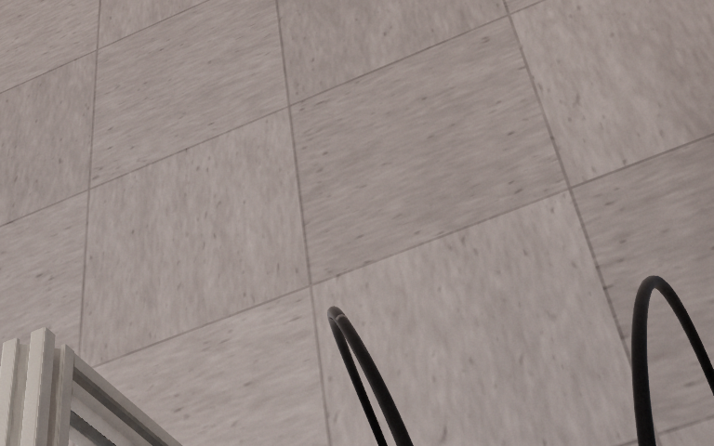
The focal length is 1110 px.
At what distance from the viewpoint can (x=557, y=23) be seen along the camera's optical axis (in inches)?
52.86

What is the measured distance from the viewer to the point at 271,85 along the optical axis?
1.497 m

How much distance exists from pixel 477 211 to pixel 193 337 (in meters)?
0.354

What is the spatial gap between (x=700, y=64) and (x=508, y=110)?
0.217 m

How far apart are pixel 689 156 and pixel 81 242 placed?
30.56 inches

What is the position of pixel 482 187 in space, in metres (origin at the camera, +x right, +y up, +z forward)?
(0.139, 0.040, 1.234)

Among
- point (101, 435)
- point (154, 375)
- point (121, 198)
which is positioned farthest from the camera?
point (121, 198)

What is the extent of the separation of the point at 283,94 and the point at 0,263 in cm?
44.5

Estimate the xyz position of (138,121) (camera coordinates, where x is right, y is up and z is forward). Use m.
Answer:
(-0.307, 0.143, 1.569)

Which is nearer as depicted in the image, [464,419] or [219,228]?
[464,419]

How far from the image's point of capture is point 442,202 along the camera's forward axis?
4.081ft

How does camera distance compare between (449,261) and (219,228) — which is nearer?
(449,261)

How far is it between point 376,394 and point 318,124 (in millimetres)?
1113

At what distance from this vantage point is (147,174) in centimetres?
148.9

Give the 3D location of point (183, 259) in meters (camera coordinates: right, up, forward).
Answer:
(-0.212, -0.045, 1.360)

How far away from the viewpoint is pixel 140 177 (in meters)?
1.490

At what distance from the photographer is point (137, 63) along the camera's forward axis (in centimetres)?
165.8

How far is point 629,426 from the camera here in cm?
99.2

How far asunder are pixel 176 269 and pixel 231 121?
23.9 centimetres

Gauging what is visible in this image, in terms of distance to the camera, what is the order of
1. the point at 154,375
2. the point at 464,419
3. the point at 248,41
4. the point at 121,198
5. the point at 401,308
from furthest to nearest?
the point at 248,41 → the point at 121,198 → the point at 154,375 → the point at 401,308 → the point at 464,419

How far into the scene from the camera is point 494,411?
105.7 centimetres

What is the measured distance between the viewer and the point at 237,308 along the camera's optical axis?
50.16 inches
